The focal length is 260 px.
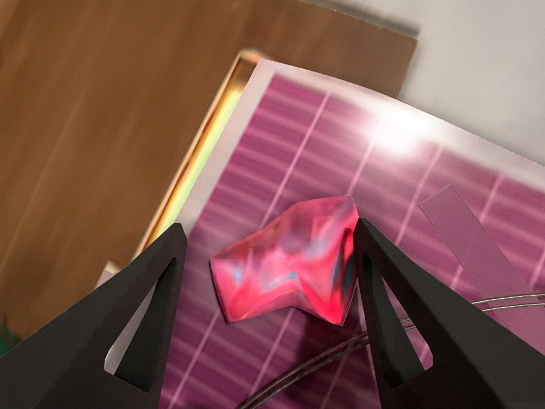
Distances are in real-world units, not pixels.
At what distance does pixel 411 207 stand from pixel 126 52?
0.579 feet

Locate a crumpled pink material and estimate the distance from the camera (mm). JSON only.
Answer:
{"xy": [305, 239], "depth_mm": 117}

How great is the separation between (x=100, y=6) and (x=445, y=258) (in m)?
0.23

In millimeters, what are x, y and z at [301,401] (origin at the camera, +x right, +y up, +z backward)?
(13, -90, -119)

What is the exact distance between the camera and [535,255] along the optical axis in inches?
4.79

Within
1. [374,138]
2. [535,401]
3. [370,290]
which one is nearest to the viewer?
[535,401]

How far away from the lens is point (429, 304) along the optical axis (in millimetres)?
67

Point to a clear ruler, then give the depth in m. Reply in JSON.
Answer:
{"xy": [491, 270], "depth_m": 0.119}

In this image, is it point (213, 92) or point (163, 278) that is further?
point (213, 92)

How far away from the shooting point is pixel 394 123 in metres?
0.13

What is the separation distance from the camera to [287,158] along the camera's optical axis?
0.436 feet

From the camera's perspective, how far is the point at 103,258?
134 millimetres

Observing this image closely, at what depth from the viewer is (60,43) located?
15.0 cm

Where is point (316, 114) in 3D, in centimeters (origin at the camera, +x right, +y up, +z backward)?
(2.3, 4.7, -13.5)

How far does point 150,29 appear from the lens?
5.85 inches

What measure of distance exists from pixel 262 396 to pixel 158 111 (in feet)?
0.50

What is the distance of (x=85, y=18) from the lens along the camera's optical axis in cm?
15.1

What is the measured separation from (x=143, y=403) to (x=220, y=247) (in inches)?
2.53
